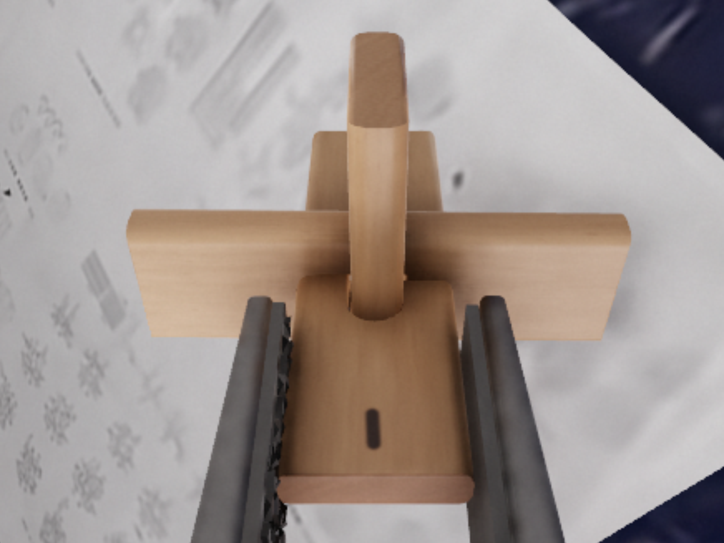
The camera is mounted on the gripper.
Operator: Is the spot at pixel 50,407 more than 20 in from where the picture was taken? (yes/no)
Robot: No.
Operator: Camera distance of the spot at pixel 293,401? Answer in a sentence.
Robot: The spot at pixel 293,401 sits about 4.8 in away.
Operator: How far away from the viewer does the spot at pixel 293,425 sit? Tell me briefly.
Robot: Somewhere near 4.7 in.
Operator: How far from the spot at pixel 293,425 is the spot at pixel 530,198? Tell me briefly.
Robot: Estimated: 3.7 in.
